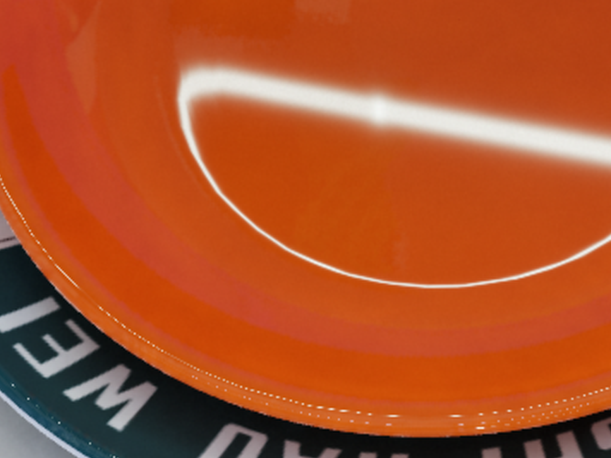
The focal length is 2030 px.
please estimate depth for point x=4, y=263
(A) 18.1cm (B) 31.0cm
B
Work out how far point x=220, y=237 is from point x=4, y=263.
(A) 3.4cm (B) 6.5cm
A
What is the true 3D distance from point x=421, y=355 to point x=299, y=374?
1.8cm
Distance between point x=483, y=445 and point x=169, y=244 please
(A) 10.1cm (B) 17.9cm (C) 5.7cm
C
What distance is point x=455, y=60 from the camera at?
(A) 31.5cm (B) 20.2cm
A
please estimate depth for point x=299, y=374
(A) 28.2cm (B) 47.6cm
A
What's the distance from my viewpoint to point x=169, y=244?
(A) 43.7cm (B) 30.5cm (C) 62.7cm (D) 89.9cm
B
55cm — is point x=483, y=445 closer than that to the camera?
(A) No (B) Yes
B
